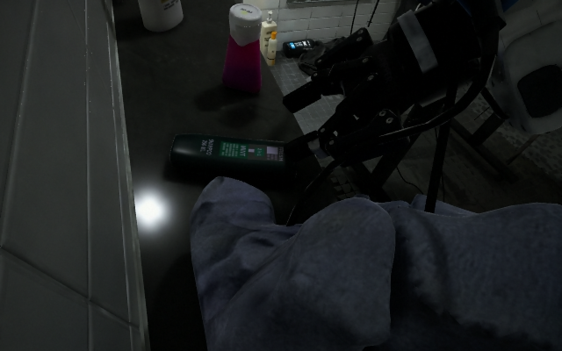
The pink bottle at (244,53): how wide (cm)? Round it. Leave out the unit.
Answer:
4
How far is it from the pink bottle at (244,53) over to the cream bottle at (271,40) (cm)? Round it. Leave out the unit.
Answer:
159
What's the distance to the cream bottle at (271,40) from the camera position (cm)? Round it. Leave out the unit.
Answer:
182
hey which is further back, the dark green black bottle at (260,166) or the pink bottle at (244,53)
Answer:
pink bottle
